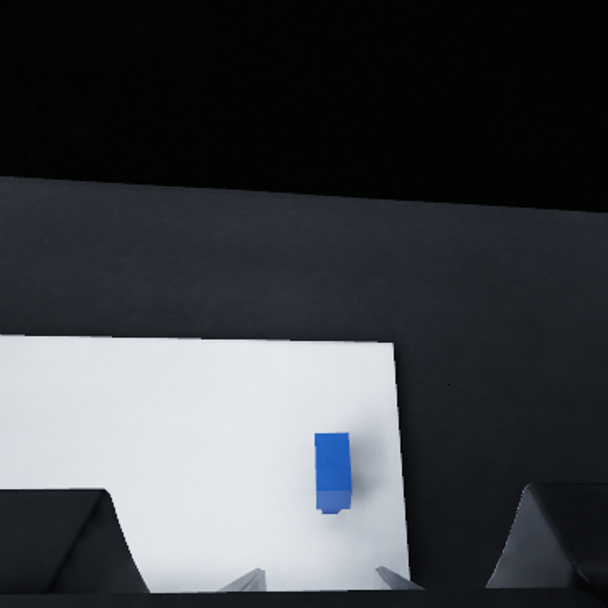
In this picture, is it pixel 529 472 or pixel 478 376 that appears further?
pixel 478 376

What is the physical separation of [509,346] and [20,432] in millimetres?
214

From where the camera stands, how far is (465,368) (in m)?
0.26

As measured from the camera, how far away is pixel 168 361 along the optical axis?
25.5 cm

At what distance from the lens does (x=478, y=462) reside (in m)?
0.23

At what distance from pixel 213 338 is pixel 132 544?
97mm

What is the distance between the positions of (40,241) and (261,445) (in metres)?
0.18

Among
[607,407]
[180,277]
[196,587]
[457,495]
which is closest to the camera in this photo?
[196,587]

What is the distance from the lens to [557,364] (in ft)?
0.84

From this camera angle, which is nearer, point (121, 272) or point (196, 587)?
point (196, 587)

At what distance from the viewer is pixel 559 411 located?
24.0cm

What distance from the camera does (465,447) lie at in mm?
230

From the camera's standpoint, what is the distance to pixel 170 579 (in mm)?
196

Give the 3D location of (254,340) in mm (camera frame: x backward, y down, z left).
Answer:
(-261, 17, 22)

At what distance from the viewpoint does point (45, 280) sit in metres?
0.30

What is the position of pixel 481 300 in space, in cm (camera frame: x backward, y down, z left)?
(-28.2, -0.2, -9.0)

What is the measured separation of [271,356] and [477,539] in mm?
111

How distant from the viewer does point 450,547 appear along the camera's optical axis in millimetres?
205

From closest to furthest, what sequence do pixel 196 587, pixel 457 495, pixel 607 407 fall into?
1. pixel 196 587
2. pixel 457 495
3. pixel 607 407

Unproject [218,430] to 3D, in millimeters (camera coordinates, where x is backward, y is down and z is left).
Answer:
(-232, 51, 34)

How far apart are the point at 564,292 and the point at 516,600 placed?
0.902 feet

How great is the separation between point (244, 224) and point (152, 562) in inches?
7.23

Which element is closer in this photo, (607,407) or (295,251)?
(607,407)
